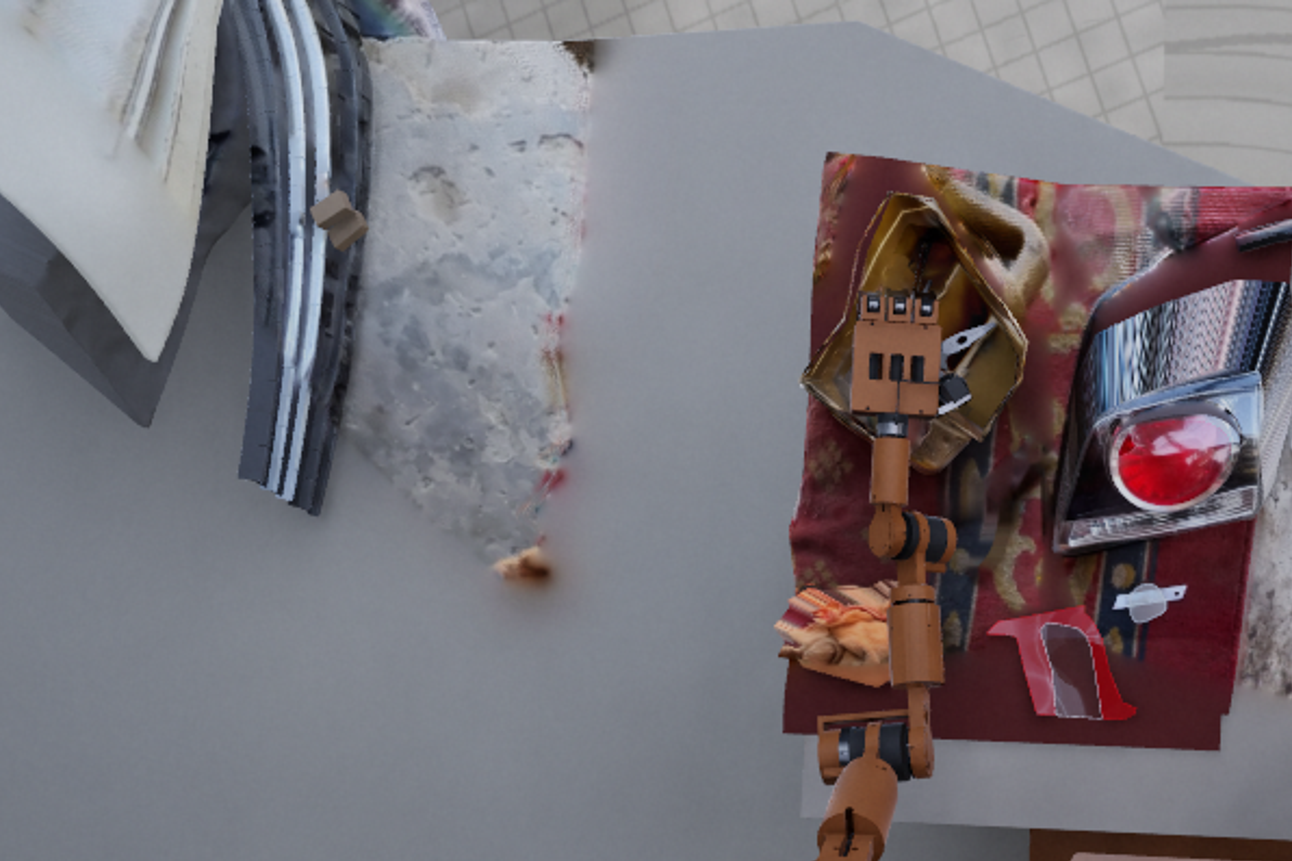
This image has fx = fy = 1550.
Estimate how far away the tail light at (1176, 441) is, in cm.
212.2
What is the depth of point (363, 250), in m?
3.361
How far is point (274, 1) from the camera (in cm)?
330.6
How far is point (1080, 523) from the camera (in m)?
2.172
